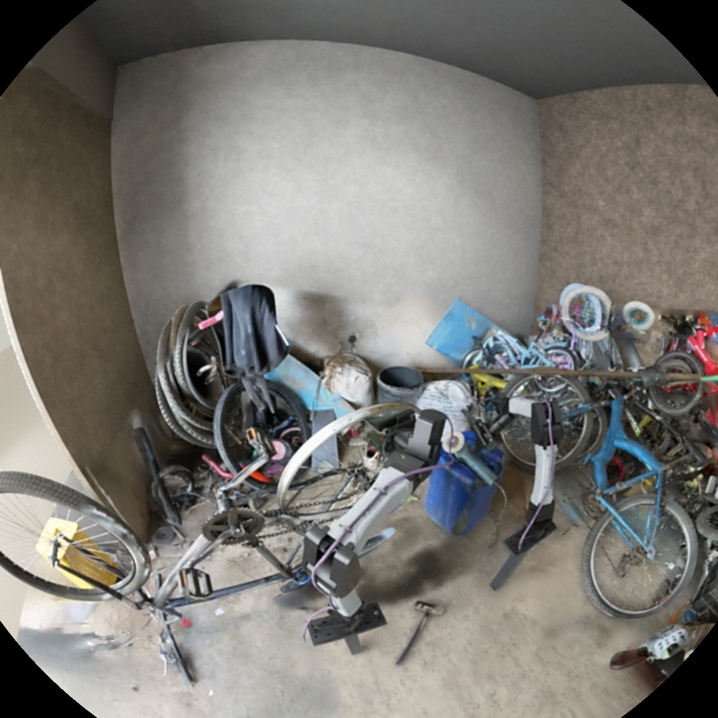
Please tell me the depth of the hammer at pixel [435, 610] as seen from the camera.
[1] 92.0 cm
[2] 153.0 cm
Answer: [1]
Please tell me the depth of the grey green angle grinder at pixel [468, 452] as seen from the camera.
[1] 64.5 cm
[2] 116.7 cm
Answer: [2]
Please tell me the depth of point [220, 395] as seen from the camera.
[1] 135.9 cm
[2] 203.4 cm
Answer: [2]
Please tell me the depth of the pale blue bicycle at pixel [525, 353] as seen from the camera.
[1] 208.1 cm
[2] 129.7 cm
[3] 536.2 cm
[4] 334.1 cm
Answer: [1]
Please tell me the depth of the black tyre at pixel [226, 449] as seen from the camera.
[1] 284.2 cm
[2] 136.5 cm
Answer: [2]
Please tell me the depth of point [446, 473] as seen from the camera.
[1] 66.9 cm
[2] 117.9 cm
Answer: [2]
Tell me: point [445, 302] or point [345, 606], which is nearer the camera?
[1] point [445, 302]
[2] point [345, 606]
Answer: [2]
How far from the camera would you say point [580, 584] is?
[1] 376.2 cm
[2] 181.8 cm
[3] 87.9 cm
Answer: [3]
